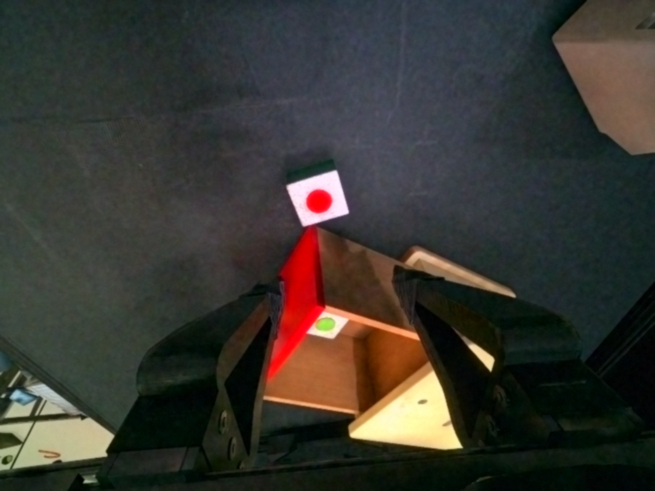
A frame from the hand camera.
Operator: How much more distant from the viewpoint is the surface at (33, 246) than the surface at (281, 80)? Round it.
Robot: 2 inches
Operator: Distance of the surface at (553, 32) from the lens? Round it.
Robot: 7 inches
Operator: Which of the surface at (545, 230) and the surface at (98, 193) is the camera farther from?
Robot: The surface at (545, 230)
Operator: Checking: how far is the surface at (296, 189) from my camera right now? Round it.
Robot: 8 inches
